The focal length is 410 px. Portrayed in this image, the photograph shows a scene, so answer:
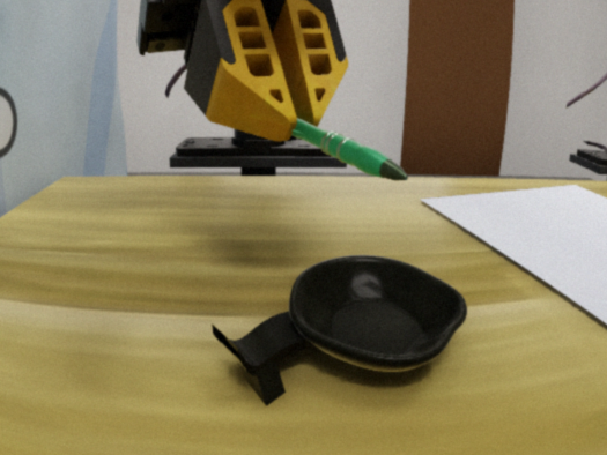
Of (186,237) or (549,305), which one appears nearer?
(549,305)

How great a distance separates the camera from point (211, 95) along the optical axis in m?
0.17

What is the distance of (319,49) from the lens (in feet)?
0.56

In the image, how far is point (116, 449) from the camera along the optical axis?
0.11m

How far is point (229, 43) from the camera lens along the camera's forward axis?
0.490 feet

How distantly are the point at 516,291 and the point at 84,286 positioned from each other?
9.15 inches

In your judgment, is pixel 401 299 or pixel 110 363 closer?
pixel 110 363

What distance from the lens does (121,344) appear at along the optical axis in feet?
0.52

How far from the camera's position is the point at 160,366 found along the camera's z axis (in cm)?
14.9

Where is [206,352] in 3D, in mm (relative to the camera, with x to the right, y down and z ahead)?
(-40, 52, 159)

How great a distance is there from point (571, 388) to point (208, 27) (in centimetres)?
20.8

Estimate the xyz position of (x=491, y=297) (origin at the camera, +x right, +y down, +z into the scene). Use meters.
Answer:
(0.098, 0.038, 0.197)

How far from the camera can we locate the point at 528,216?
29.6cm

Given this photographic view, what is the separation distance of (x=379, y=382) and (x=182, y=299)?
10.3 cm

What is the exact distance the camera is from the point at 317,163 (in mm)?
472

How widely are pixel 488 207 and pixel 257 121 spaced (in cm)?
23.1
